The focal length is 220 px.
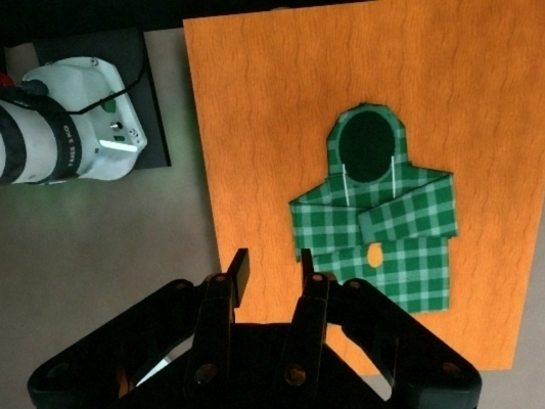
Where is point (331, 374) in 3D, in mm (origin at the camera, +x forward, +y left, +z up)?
(68, -19, -53)

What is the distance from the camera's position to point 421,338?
7.5 cm

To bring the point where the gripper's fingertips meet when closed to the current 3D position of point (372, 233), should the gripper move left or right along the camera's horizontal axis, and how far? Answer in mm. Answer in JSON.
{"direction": "right", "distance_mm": 175}

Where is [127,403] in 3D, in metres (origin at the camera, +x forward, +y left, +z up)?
(0.066, 0.040, -0.056)

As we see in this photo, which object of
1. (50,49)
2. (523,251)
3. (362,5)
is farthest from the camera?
(50,49)

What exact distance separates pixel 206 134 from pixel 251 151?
80mm

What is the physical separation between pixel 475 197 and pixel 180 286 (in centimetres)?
47.5

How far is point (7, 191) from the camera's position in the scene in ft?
1.783

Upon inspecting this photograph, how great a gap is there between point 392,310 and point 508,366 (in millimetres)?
639

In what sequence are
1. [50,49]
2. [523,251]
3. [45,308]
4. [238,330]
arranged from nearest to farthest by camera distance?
[238,330]
[523,251]
[50,49]
[45,308]

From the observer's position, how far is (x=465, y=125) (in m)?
0.340

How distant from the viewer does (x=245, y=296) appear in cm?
44.9

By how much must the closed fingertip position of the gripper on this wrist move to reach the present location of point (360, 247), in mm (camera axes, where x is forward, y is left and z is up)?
(234, -161, -38)

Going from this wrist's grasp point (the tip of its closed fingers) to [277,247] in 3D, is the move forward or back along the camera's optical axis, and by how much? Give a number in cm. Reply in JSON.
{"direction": "forward", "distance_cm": 25.4}

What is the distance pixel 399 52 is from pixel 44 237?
0.820 metres

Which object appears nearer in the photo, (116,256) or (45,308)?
(116,256)

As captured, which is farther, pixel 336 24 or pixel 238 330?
pixel 336 24

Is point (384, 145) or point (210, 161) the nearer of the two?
point (384, 145)

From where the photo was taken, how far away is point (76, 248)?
0.563m

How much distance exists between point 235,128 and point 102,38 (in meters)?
0.311

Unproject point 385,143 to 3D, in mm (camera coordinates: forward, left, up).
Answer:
(354, -189, 100)

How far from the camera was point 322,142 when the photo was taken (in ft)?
1.208

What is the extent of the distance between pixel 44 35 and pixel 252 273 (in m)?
0.571

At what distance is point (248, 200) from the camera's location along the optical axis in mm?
403

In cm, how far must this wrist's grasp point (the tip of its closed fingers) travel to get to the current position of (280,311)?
33.4

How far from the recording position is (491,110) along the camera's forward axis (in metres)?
0.331

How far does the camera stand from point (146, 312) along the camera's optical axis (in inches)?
3.88
